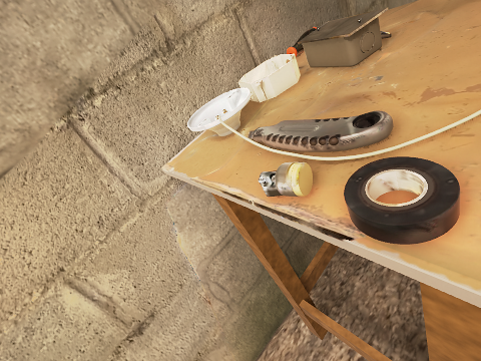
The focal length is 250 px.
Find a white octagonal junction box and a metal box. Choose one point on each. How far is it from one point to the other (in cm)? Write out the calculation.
White octagonal junction box: pixel (263, 87), depth ≈ 39.7 cm
Metal box: pixel (329, 50), depth ≈ 36.3 cm
Offset across the image ≈ 10.1 cm
Depth offset = 39.7 - 36.3 = 3.4 cm
Distance = sqrt(offset across the image^2 + depth offset^2) = sqrt(10.1^2 + 3.4^2) = 10.7 cm
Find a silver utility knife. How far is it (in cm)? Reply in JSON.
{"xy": [370, 124], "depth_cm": 22.3}
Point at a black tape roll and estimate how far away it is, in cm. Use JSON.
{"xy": [444, 189], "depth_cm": 13.7}
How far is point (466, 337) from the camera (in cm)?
20.5
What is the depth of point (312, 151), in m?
0.245
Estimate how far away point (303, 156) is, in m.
0.230
